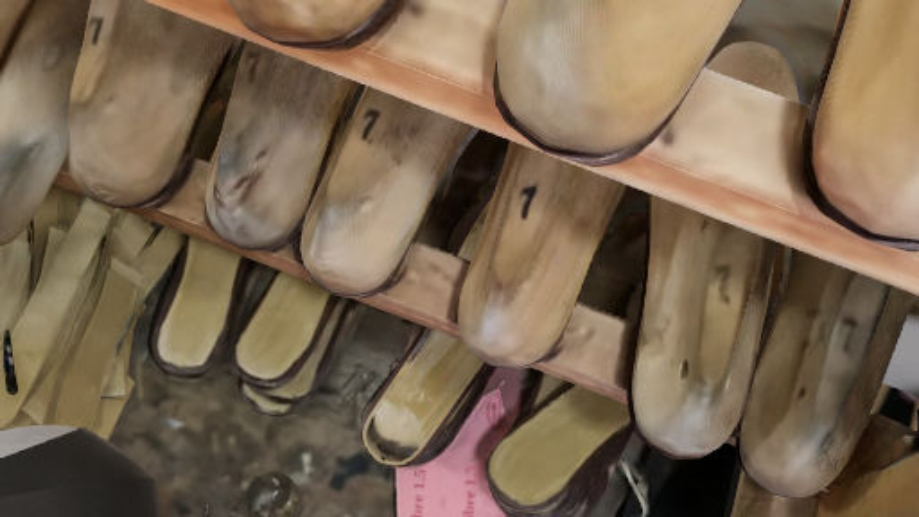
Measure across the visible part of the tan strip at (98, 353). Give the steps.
Physical size: about 3.2 cm
Endpoints: (75, 345), (116, 360)
Size in the image = sqrt((116 - 75)^2 + (360 - 345)^2) = 44 px
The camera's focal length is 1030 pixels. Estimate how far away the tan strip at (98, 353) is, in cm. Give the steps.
Depth = focal length * physical size / size in the image = 1030 * 3.2 / 44 = 74.9 cm
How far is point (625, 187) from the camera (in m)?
0.562
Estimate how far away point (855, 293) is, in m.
0.465
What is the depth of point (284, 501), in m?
0.748
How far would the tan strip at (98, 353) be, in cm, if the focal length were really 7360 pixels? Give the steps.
Depth = focal length * physical size / size in the image = 7360 * 3.2 / 44 = 535.3 cm
